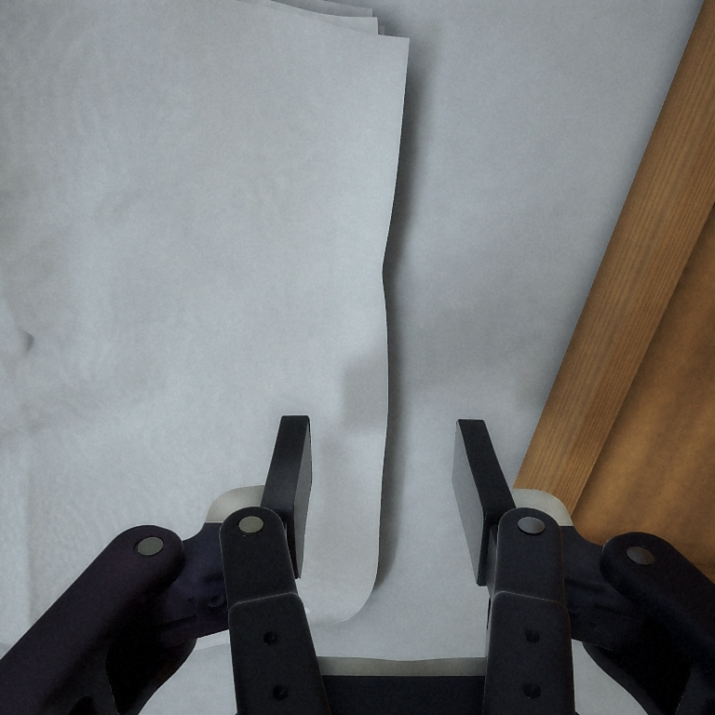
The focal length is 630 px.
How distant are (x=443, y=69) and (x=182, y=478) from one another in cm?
13.7

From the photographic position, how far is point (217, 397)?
0.593 feet

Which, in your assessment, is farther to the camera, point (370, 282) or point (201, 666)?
point (201, 666)

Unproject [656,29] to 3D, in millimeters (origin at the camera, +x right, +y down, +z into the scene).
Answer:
(69, -76, 146)

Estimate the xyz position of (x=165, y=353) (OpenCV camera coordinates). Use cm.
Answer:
(-5.4, -0.1, 17.5)

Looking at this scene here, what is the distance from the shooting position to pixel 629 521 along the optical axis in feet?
0.662

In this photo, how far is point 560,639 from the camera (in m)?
0.094

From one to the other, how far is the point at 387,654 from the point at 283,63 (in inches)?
8.22

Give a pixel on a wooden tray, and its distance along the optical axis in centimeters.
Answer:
(658, 224), 14.5 centimeters

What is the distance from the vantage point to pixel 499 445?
19.8 cm

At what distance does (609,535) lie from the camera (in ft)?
0.671

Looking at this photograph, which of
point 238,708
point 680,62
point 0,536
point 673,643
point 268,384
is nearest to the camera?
point 238,708

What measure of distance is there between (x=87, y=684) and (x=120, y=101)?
0.120 metres

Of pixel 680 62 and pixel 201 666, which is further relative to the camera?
pixel 201 666

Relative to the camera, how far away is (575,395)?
17.2 cm

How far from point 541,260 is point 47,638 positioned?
0.141 m

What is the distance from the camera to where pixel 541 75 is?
150 millimetres

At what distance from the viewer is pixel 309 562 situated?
0.211 metres
